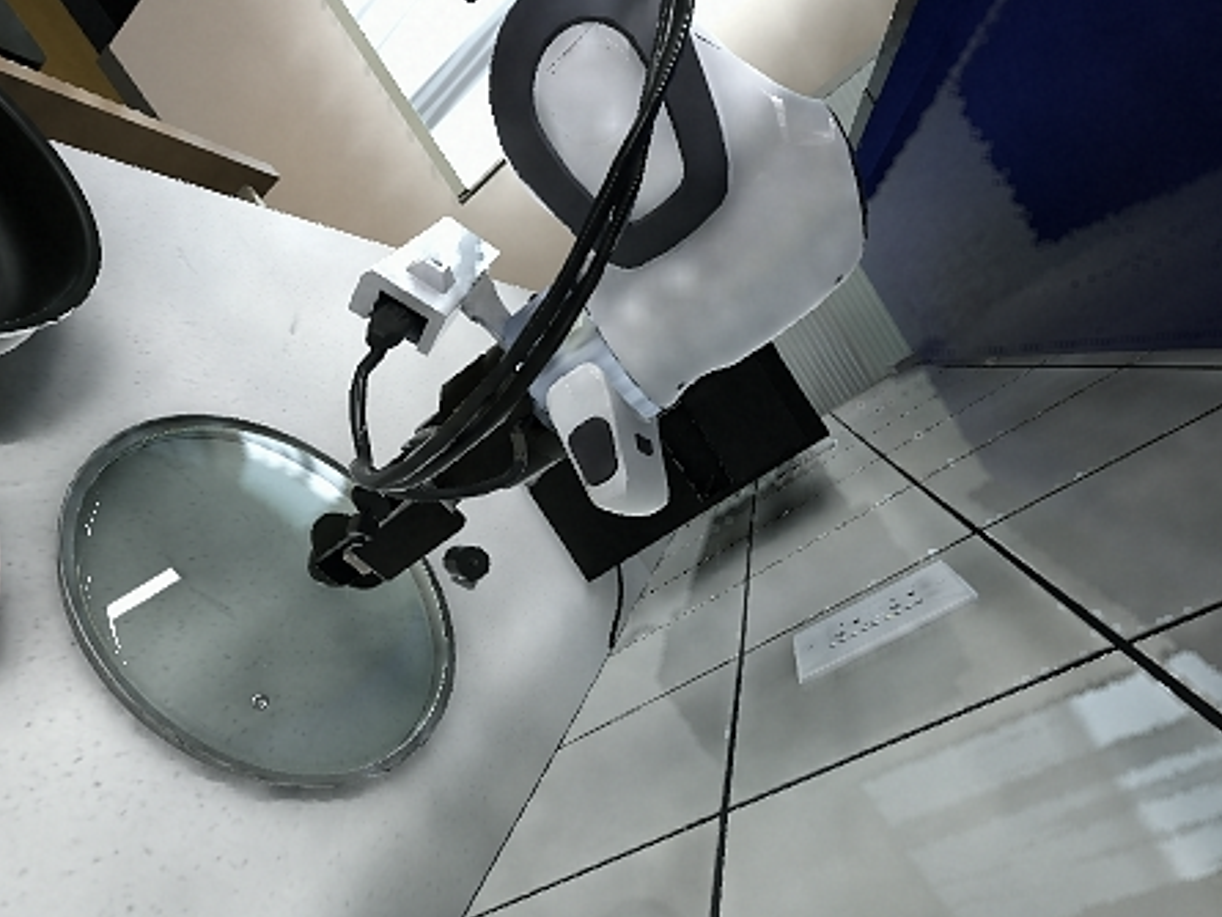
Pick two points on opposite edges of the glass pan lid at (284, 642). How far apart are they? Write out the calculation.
Actual size ≈ 26.3 cm
Endpoints: (103, 442), (396, 765)
Size in the image = √((396 − 103)² + (765 − 442)²) = 436 px
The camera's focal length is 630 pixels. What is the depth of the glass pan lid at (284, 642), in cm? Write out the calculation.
Depth = focal length × actual size ÷ size in the image = 630 × 26.3 ÷ 436 = 38.0 cm
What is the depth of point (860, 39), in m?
1.53
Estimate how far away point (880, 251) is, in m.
1.24
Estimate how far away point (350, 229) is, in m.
1.95
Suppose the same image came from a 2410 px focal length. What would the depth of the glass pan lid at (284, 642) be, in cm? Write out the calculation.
Depth = focal length × actual size ÷ size in the image = 2410 × 26.3 ÷ 436 = 145.4 cm
